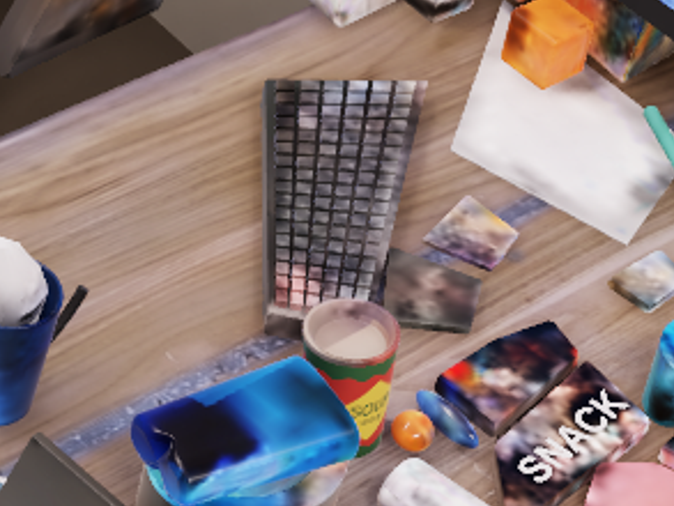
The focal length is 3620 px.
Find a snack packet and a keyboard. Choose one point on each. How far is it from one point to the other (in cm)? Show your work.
Snack packet: at (596, 405), depth ≈ 247.7 cm
Keyboard: at (323, 152), depth ≈ 259.3 cm
Offset in the image plane ≈ 26.8 cm
Depth offset = 259.3 - 247.7 = 11.6 cm
Straight-line distance = √(offset in the image plane² + depth offset²) = √(26.8² + 11.6²) = 29.2 cm
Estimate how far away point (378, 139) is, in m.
2.619
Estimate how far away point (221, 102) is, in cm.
265.1
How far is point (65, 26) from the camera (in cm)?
269.1
